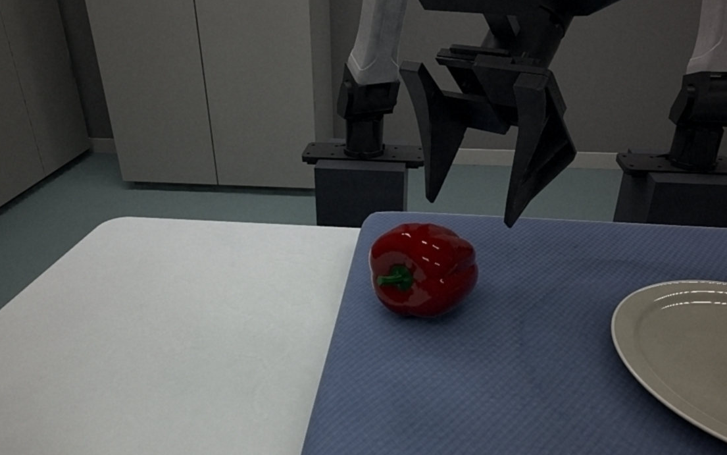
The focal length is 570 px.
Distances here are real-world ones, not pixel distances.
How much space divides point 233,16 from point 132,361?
1.94 meters

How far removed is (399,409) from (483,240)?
24.9 centimetres

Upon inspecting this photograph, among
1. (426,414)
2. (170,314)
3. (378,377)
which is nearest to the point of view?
(426,414)

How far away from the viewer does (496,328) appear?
0.46m

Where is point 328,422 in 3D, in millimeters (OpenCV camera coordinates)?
(-23, 128, 380)

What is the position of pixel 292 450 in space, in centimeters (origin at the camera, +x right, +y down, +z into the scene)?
(-5.1, 15.9, 41.3)

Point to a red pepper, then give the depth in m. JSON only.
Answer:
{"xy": [404, 284], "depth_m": 0.451}

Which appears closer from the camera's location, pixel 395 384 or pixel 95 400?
pixel 395 384

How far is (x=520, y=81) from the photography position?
395 mm

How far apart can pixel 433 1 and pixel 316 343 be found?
0.30 metres

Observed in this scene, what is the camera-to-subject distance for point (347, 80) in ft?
2.84

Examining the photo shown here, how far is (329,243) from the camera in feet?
2.22

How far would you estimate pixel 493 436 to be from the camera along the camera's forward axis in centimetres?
36.7

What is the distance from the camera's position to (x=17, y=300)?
57.6 cm

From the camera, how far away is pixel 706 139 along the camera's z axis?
84.0cm

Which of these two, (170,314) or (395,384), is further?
(170,314)

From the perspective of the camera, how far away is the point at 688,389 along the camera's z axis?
38.8cm

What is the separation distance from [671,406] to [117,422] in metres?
0.39
